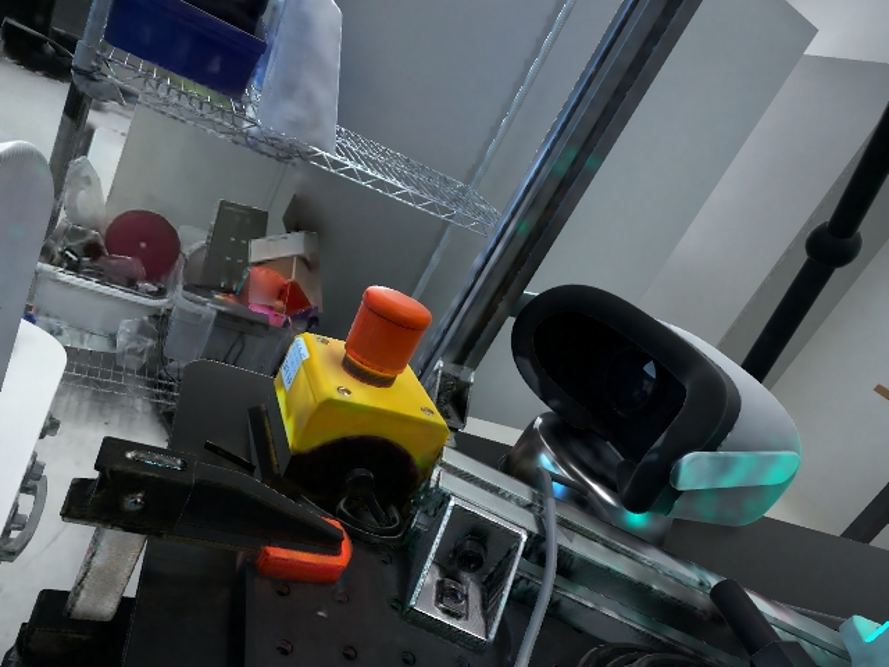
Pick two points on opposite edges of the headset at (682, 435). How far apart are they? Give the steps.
True span ~ 18.8 cm
Edge pixels: (540, 293), (762, 515)
Apparent span = sqrt((762 - 540)**2 + (515 - 293)**2) = 314 px
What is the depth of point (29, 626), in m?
0.238
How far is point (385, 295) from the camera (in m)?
0.315
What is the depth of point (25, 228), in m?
0.165
